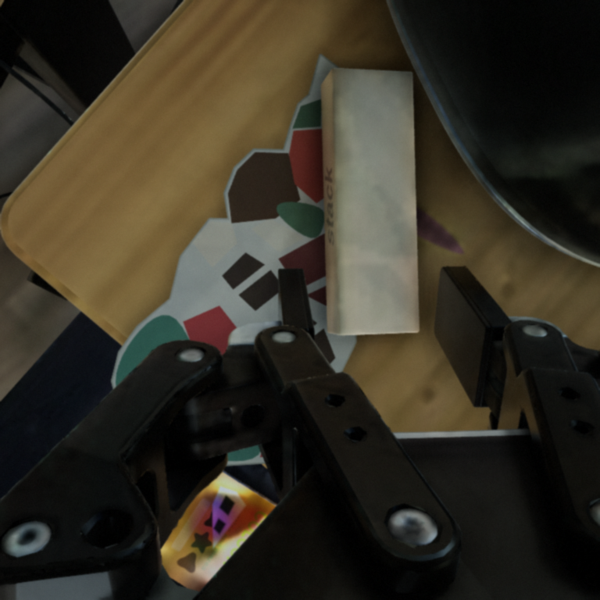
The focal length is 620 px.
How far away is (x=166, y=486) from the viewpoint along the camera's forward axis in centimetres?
10.7

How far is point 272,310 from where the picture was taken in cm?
18.7

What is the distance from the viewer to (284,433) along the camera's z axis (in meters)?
0.11

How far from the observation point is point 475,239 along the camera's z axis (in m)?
0.19

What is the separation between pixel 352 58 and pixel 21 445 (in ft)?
2.18

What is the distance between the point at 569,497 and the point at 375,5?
0.16m

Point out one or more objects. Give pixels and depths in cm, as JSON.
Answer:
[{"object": "cream wooden block", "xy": [365, 183], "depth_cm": 17.4}]

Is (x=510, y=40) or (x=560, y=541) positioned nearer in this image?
(x=560, y=541)

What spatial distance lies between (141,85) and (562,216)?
0.414ft

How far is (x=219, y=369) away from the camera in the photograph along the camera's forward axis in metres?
0.12

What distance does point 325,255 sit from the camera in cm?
18.6

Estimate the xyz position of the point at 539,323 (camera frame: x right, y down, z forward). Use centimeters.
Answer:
(5.1, 0.5, 13.1)

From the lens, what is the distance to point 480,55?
14.4 centimetres

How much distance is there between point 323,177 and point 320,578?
0.13 meters

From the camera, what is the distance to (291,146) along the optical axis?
7.36 inches

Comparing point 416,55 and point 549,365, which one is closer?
point 549,365

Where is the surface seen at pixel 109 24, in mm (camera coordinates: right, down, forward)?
(-214, -310, 695)

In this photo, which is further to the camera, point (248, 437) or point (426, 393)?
point (426, 393)
